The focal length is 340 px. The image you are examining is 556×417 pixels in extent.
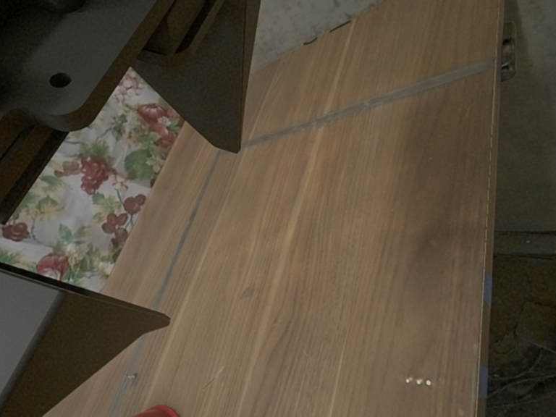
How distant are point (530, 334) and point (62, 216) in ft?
3.881

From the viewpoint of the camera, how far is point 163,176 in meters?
0.833

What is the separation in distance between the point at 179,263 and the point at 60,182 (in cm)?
36.4

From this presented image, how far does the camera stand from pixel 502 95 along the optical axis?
2.113 ft

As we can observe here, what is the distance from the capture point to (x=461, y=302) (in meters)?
0.266

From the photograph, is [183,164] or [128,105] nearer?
[183,164]

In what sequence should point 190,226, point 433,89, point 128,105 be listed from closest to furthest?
1. point 433,89
2. point 190,226
3. point 128,105

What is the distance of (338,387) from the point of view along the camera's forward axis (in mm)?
298

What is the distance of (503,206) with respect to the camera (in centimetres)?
96.6

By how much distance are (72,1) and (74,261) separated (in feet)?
2.615

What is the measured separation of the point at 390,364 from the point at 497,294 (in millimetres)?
938

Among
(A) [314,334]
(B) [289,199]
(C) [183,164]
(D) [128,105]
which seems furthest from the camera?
(D) [128,105]

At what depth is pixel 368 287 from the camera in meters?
0.325

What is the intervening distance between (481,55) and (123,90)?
2.445ft

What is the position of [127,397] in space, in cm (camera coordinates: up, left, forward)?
(-27.6, 21.9, 49.4)

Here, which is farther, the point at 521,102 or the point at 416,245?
the point at 521,102

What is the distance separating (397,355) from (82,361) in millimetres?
272

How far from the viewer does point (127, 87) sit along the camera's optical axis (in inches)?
31.82

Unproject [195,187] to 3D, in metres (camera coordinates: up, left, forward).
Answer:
(0.043, 0.166, 0.682)

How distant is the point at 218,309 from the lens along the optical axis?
455 millimetres

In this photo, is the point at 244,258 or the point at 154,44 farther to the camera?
the point at 244,258

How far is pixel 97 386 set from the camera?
0.565 metres

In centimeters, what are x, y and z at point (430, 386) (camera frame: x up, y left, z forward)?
(-13.3, -11.4, 25.3)
